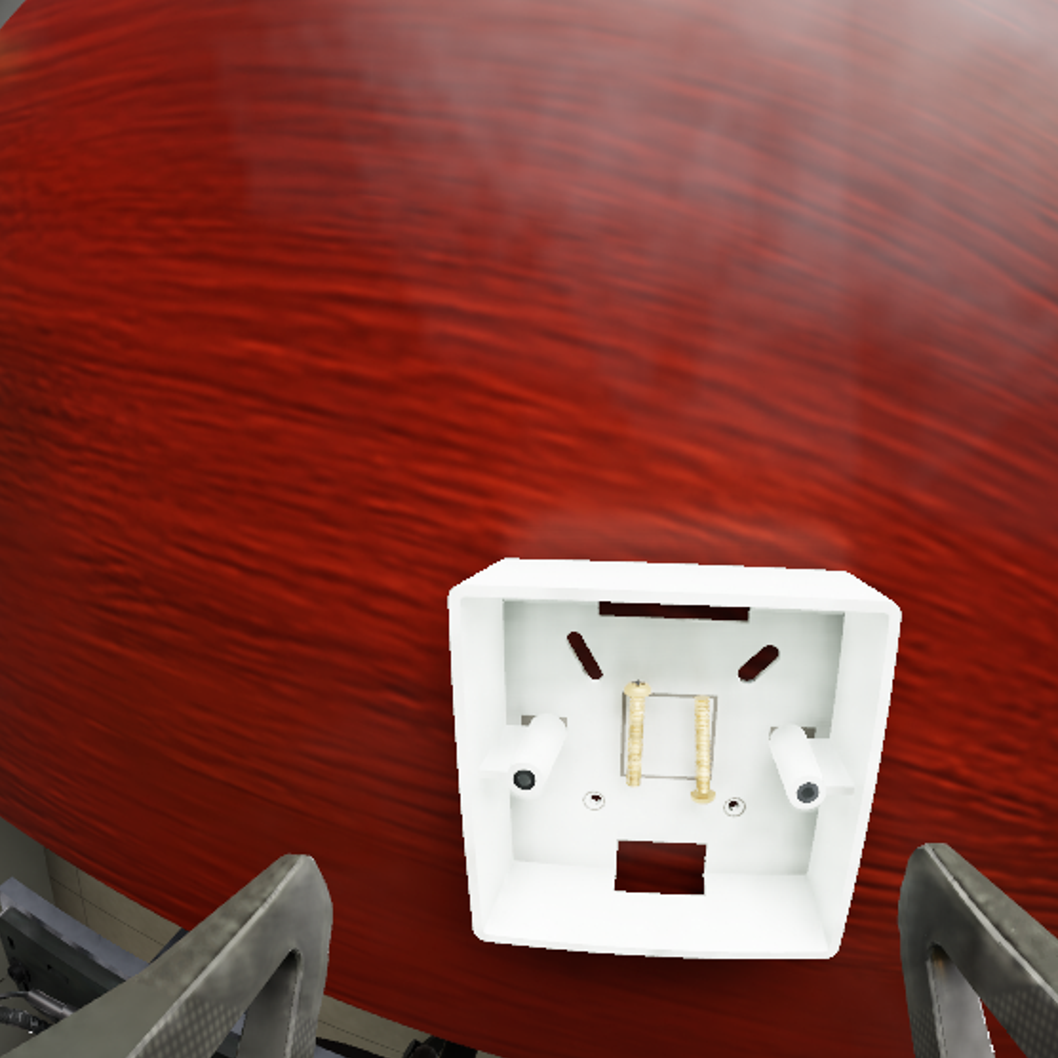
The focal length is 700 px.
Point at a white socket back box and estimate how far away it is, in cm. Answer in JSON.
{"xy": [821, 744], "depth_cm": 16.4}
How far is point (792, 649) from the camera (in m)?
0.162
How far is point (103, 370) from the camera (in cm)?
16.3
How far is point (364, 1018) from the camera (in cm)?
121.0
